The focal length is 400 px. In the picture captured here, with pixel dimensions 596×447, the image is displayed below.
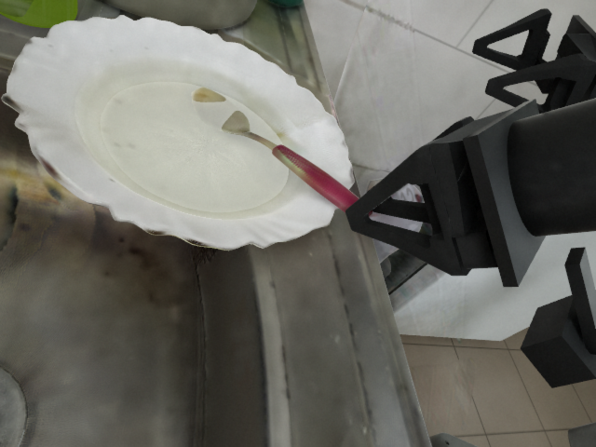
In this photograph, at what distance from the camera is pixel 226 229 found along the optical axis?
228 mm

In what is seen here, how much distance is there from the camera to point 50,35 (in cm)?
26.0

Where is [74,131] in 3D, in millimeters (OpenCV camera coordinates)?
(-131, -54, 233)

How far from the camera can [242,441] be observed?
0.222m

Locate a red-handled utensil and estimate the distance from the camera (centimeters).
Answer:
[334, 196], 27.1 centimeters

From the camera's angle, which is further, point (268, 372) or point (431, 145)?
point (268, 372)

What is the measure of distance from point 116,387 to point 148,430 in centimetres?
3.7

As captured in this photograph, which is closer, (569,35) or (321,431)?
(321,431)

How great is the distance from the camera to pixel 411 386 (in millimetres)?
243

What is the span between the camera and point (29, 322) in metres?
0.283

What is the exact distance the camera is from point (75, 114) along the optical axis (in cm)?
25.0

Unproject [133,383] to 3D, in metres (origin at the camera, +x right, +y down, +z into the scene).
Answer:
(-0.118, 0.114, 0.284)

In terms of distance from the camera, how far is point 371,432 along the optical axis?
22.2cm

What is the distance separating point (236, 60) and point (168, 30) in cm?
5.9

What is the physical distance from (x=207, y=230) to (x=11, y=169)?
218 millimetres

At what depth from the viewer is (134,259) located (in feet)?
1.120

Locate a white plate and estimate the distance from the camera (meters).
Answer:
[137,155], 0.263 meters

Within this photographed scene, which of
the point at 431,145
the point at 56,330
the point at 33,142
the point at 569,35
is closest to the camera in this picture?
the point at 431,145

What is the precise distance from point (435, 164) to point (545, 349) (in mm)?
108
